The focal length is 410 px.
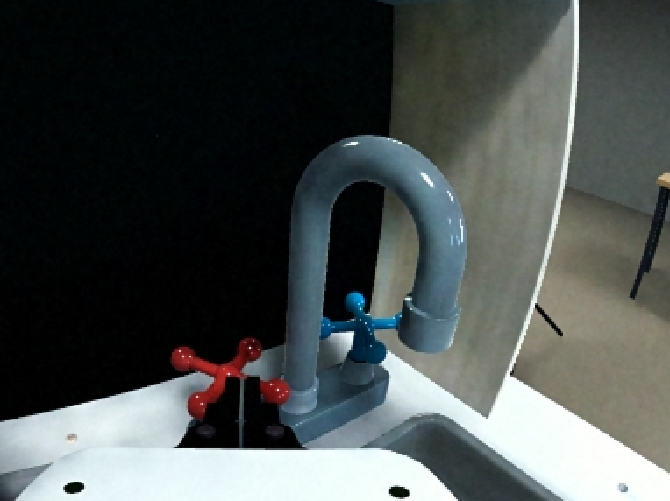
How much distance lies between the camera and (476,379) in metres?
0.248

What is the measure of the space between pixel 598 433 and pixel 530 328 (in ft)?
5.996

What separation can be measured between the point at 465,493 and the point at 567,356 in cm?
176.3

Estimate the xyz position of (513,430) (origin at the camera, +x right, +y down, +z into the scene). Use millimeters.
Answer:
(120, 114, 235)

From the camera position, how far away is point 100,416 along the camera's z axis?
207mm

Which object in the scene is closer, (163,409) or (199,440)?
(199,440)

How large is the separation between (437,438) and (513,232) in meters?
0.134

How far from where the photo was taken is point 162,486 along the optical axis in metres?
0.072

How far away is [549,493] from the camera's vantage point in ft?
0.600

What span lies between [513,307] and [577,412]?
1498mm

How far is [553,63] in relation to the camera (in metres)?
0.172

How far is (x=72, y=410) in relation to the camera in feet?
0.672

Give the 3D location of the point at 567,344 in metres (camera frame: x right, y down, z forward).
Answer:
(1.129, 0.442, 1.738)

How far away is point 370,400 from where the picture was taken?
0.799 feet

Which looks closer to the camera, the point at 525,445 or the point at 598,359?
the point at 525,445

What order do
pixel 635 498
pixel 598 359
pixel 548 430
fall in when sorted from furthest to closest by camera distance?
pixel 598 359, pixel 548 430, pixel 635 498

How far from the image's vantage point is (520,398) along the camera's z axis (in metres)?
0.263
